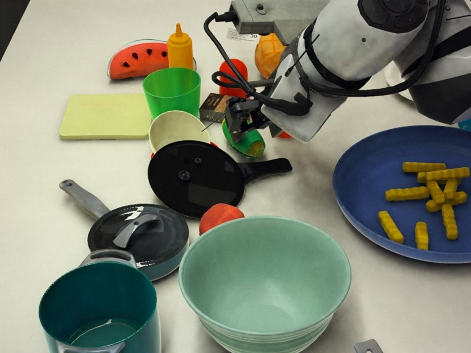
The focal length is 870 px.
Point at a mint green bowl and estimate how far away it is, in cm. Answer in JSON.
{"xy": [227, 281], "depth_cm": 91.5}
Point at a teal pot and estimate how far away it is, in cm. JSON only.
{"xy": [129, 315], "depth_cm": 90.5}
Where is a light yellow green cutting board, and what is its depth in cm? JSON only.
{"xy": [115, 123], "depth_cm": 120.5}
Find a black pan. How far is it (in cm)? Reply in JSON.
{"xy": [198, 188], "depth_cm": 107.0}
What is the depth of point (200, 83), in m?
1.14
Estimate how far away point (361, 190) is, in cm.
106.7
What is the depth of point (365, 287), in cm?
94.6
